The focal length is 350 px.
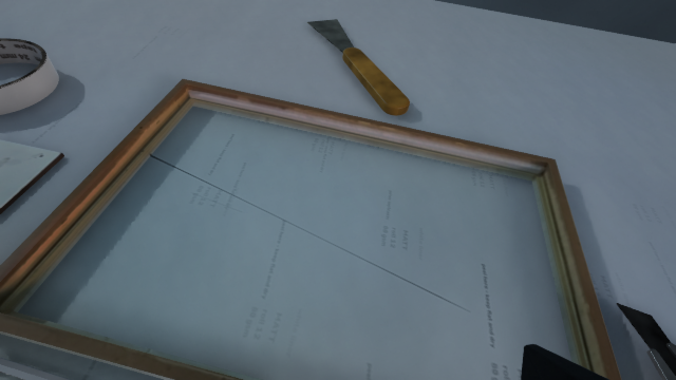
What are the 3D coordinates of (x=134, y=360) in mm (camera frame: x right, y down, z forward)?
(-91, 76, 157)

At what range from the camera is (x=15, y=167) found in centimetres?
23.9

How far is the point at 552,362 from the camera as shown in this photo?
87mm

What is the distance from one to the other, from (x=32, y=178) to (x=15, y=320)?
11.3cm

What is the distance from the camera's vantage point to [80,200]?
21.2 centimetres

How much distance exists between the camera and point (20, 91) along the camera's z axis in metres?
0.275

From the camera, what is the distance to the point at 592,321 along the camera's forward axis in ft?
0.629

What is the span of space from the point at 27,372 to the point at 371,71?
333mm

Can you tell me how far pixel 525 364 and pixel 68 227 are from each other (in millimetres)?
240

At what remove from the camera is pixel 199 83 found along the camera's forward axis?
29.9 centimetres

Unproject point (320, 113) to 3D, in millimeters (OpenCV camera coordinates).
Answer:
(-14, -63, 289)

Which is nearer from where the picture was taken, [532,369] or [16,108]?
[532,369]

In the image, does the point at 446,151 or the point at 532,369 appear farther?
the point at 446,151

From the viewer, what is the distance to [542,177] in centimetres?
28.0

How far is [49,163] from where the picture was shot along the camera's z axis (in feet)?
0.801

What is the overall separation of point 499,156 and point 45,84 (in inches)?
14.93

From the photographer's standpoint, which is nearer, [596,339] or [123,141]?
[596,339]

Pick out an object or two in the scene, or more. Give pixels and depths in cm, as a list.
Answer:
- white masking tape roll (23,87): 27.6 cm
